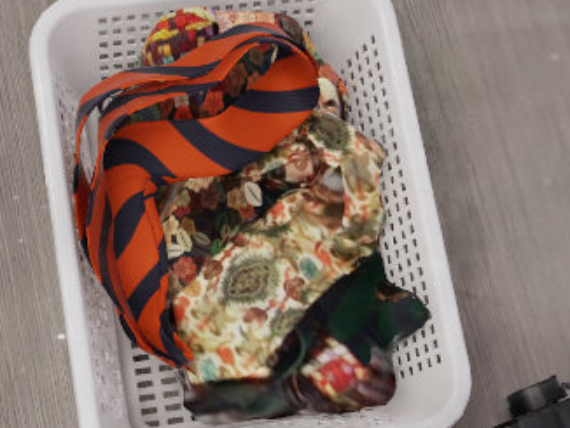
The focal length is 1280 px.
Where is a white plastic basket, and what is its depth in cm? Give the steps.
Position in the image: (65, 35)
Edges: (54, 246), (433, 192)
Size in the image = sqrt((433 - 54)^2 + (246 - 192)^2) = 383 px
Physical size ≈ 26.7 cm
Distance = focal length * physical size / size in the image = 1280 * 26.7 / 383 = 89.2 cm
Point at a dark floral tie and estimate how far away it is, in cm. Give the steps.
Position in the image: (219, 207)
Edges: (171, 201), (220, 248)
Size in the image = sqrt((220 - 171)^2 + (248 - 201)^2) = 68 px
Physical size ≈ 4.9 cm
Distance = focal length * physical size / size in the image = 1280 * 4.9 / 68 = 92.2 cm
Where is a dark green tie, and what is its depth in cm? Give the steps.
Position in the image: (369, 301)
Edges: (336, 276), (412, 335)
Size in the image = sqrt((412 - 336)^2 + (335 - 276)^2) = 96 px
Physical size ≈ 6.9 cm
Distance = focal length * physical size / size in the image = 1280 * 6.9 / 96 = 92.0 cm
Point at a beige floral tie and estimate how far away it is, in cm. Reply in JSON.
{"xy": [319, 214], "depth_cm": 92.7}
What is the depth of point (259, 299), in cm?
90.5
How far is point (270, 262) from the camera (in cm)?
91.5
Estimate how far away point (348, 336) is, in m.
0.915
